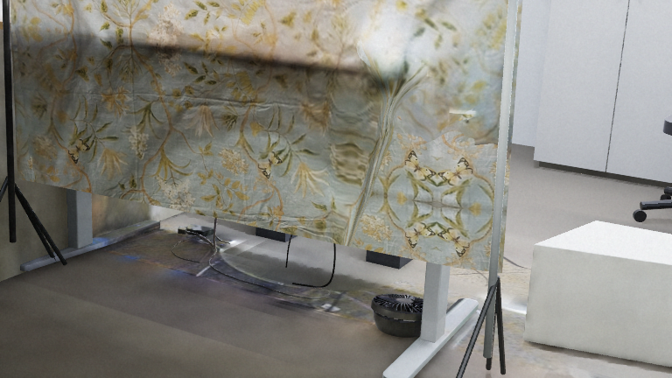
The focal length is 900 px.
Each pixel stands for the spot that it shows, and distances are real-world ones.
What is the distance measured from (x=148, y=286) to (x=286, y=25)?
1163 millimetres

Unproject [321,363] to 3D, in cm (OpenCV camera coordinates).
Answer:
(-4.2, 50.4, 259.7)

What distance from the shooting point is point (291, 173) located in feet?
8.080

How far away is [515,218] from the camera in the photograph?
159.88 inches

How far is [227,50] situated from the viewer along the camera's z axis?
2.445 meters

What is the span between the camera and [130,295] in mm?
3003

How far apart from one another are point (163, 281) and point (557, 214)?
1.925 metres

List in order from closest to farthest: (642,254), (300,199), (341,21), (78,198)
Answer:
(341,21)
(300,199)
(642,254)
(78,198)

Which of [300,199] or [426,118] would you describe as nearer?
[426,118]

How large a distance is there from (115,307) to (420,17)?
1.415m

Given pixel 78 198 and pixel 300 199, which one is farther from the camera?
pixel 78 198

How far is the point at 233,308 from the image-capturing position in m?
2.942

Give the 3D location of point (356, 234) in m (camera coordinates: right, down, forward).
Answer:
(0.056, 0.125, 2.437)

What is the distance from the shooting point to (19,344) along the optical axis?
2.618m

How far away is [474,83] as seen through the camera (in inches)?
84.43

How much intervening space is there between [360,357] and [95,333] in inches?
31.47

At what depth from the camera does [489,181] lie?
7.370 feet

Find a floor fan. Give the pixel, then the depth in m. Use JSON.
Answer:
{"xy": [395, 311], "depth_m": 2.759}
